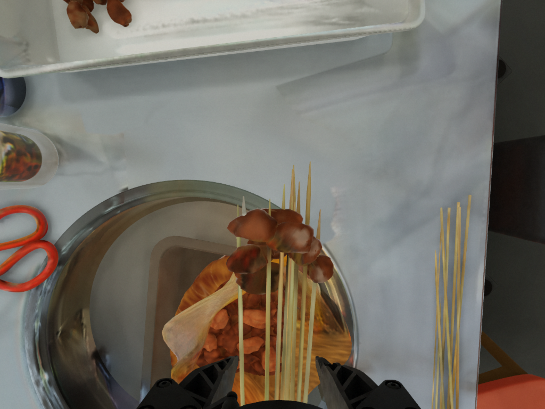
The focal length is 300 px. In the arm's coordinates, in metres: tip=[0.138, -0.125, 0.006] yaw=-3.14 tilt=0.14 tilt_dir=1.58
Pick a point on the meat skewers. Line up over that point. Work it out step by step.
Meat skewers: at (120, 12)
Where the gripper would land: (276, 344)
Offset right in the picture ≈ -0.160 m
Offset up in the picture ≈ 0.278 m
Picture right, in the arm's axes = (cos(yaw), sin(yaw)) = (cos(-3.14), sin(-3.14)) = (-1.000, -0.002)
Picture up, in the arm's axes = (-sin(yaw), cos(yaw)) = (0.002, -1.000)
Move = offset right × picture right + offset up × picture up = -0.160 × (-1.000, -0.002) + 0.278 × (0.002, -1.000) = (0.161, -0.278) m
Target = tip + move = (0.138, -0.125) + (0.161, -0.278) = (0.299, -0.403) m
Distance to move = √(0.161² + (-0.278)²) = 0.321 m
Lined up before the move (within 0.02 m)? 0.321 ≥ 0.02, so no
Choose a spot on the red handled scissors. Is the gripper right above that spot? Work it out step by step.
Red handled scissors: at (29, 243)
Where the gripper would land: (276, 344)
Offset right in the picture ≈ -0.276 m
Offset up in the picture ≈ 0.035 m
Picture right, in the arm's axes = (cos(yaw), sin(yaw)) = (cos(-3.14), sin(-3.14)) = (-1.000, -0.002)
Picture up, in the arm's axes = (-sin(yaw), cos(yaw)) = (0.002, -1.000)
Move = offset right × picture right + offset up × picture up = -0.276 × (-1.000, -0.002) + 0.035 × (0.002, -1.000) = (0.276, -0.034) m
Target = tip + move = (0.138, -0.125) + (0.276, -0.034) = (0.414, -0.159) m
Distance to move = √(0.276² + (-0.034)²) = 0.278 m
Lined up (within 0.02 m)? 0.278 ≥ 0.02, so no
